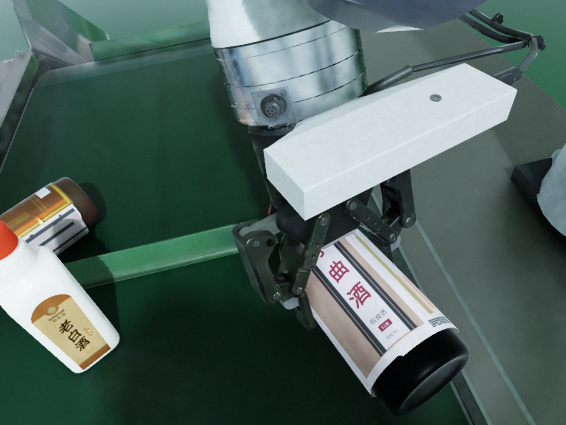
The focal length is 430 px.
Is the green belt cleat near (172, 35) further back in the scene than the black bottle near (408, 336)? Reply YES or NO.
YES.
Is it the surface at (49, 221) or the white bottle near (71, 336) that's closer to the camera?
The white bottle near (71, 336).
Judging by depth only, is the surface at (490, 313) nearer to the viewer than the surface at (507, 392)? Reply YES or NO.
NO.
which is nearer, the surface at (217, 24) or the surface at (0, 251)
The surface at (217, 24).
